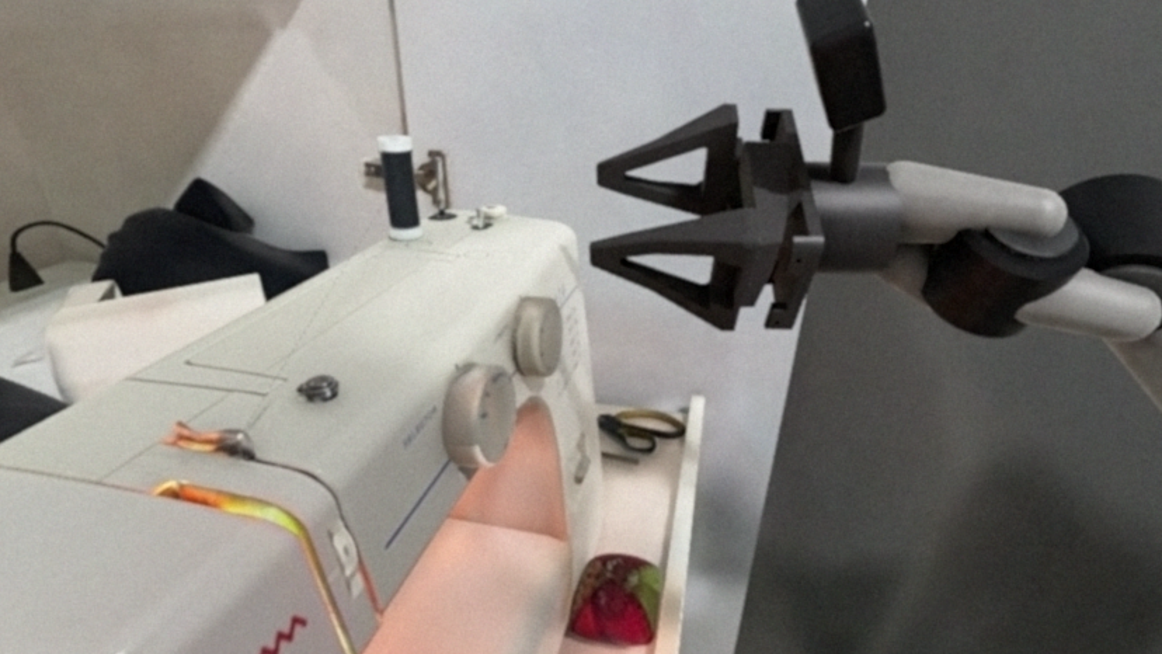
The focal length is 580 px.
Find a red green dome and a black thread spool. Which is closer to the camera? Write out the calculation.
Red green dome: at (597, 611), depth ≈ 40.5 cm
Black thread spool: at (406, 194), depth ≈ 33.5 cm
Compare the depths: 33.5 < 40.5
Answer: black thread spool
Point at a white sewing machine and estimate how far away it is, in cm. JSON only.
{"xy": [247, 534], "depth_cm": 14.9}
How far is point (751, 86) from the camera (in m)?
0.551
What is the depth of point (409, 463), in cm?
20.8
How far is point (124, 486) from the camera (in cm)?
15.7
